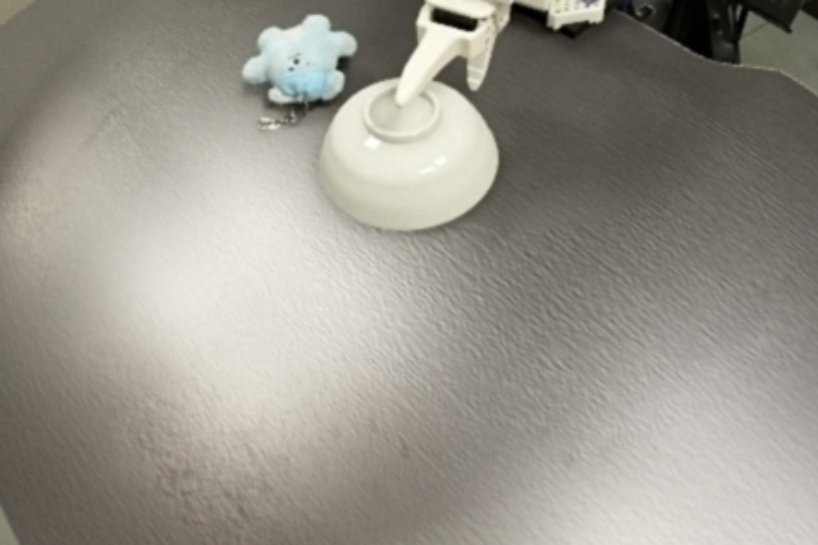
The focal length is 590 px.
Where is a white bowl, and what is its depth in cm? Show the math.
Location: (366, 181)
Opposite edges: (321, 154), (498, 154)
Span in the image = 498 - 321 = 177 px
Physical span ~ 13.0 cm
Depth = focal length * physical span / span in the image = 590 * 13.0 / 177 = 43.3 cm
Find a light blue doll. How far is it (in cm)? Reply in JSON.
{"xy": [301, 61], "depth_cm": 45.8}
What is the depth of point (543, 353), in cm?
35.4
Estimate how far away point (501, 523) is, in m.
0.309
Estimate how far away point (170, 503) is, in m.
0.342
